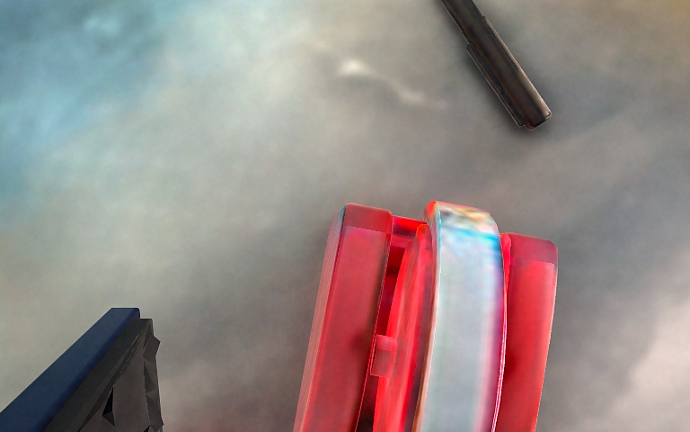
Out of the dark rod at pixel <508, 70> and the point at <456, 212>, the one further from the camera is the dark rod at pixel <508, 70>.
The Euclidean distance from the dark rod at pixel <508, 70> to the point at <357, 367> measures 12.5 cm.
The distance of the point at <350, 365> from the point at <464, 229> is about 3.9 cm.
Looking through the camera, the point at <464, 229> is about 12.4 cm away.
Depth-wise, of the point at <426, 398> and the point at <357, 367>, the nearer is the point at <426, 398>.
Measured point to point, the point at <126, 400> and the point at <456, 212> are 8.6 cm apart.
